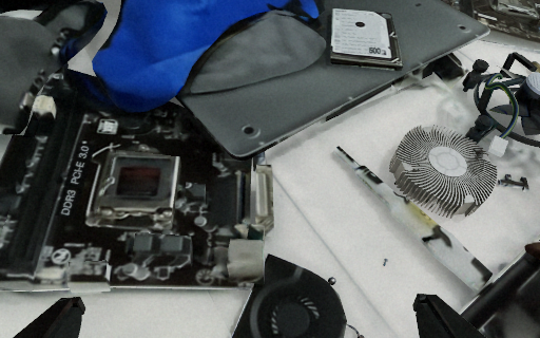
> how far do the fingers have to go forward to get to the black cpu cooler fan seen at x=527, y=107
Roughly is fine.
10 inches
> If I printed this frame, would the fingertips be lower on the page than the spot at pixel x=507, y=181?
yes
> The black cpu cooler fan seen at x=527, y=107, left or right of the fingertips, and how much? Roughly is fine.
right: 9 inches
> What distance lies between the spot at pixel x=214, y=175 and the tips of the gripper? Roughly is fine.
9 inches
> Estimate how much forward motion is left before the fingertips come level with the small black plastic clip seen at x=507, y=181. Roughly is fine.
9 inches
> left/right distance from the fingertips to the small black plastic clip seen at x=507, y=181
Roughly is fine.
right: 9 inches
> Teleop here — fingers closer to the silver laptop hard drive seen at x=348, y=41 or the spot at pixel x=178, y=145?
the spot at pixel x=178, y=145
